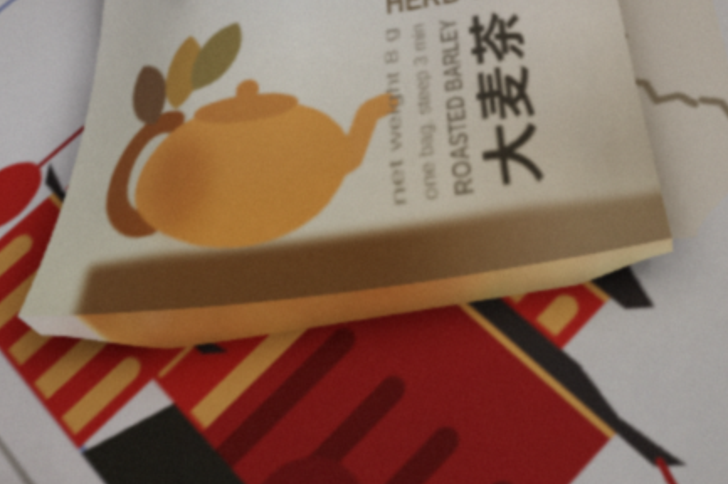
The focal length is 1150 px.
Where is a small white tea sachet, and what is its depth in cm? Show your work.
Location: (226, 204)
Edge pixels: (77, 152), (722, 40)
Size in the image = sqrt((722 - 77)**2 + (152 - 40)**2) = 655 px
Physical size ~ 11.0 cm
Distance = focal length * physical size / size in the image = 1150 * 11.0 / 655 = 19.3 cm
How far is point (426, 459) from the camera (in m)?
0.166
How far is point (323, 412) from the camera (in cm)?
17.3
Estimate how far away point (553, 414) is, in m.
0.166
